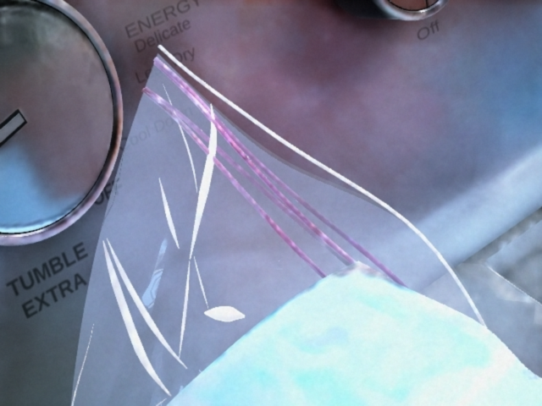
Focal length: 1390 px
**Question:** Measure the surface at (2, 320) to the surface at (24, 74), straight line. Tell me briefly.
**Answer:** Looks like 7.3 centimetres.

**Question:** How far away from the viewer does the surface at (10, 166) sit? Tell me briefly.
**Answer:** It's 35.4 centimetres away.

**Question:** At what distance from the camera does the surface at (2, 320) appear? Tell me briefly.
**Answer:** About 38.4 centimetres from the camera.

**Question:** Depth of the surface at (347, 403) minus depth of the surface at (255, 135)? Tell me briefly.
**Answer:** Just about -8.3 centimetres.

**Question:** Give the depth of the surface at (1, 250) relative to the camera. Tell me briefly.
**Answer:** Somewhere near 38.2 centimetres.

